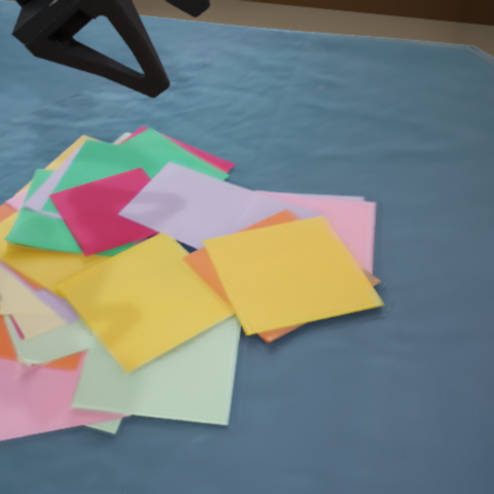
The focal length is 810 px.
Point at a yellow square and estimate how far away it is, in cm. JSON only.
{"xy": [282, 278], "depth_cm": 49.9}
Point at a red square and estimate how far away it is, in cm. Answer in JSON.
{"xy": [109, 232], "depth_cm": 53.9}
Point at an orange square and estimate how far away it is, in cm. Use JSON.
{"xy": [198, 266], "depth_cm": 51.0}
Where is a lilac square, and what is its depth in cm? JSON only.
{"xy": [176, 202], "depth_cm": 55.9}
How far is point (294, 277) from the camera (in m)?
0.500
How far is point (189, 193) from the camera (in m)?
0.566
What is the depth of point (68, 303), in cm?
49.5
